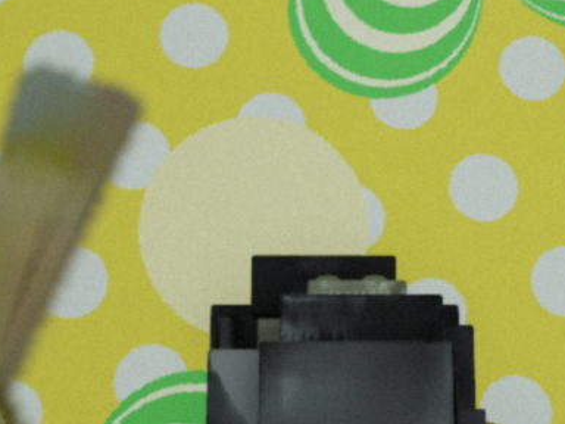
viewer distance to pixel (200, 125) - 30.5cm
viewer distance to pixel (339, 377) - 17.4cm
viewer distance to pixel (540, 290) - 28.6cm
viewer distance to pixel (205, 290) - 29.2cm
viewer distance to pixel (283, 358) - 17.6cm
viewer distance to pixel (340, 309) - 18.2cm
